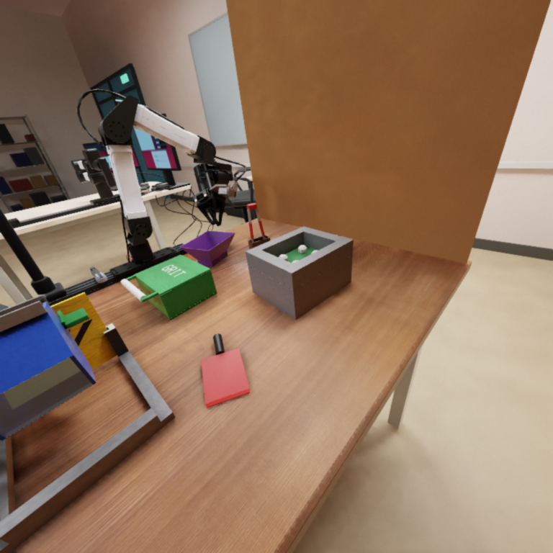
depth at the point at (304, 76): 73.1 centimeters
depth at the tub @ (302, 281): 49.7 centimeters
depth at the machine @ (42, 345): 27.3 centimeters
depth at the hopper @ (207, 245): 83.8 centimeters
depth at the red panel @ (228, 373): 42.1 centimeters
